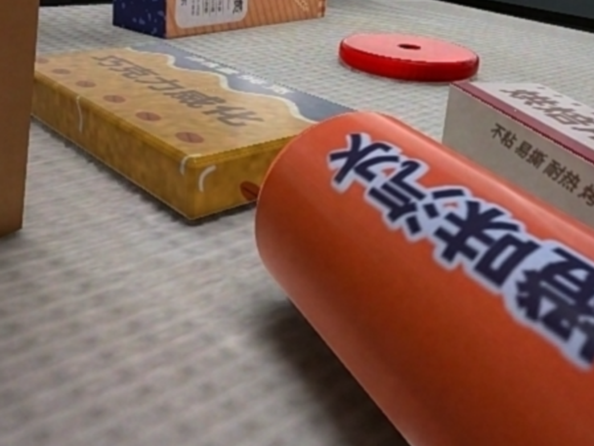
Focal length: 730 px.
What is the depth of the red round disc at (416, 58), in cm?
47.6
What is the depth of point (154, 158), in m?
0.248
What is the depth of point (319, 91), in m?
0.411
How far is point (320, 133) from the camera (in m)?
0.177
